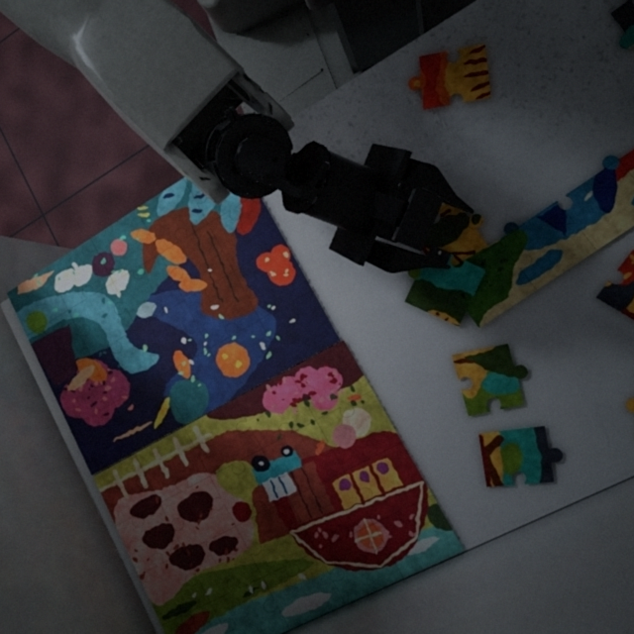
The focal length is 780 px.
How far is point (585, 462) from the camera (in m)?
0.707
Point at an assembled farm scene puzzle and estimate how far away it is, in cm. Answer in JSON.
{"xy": [279, 516], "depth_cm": 78.8}
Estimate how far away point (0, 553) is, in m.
0.696
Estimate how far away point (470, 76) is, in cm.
74.2
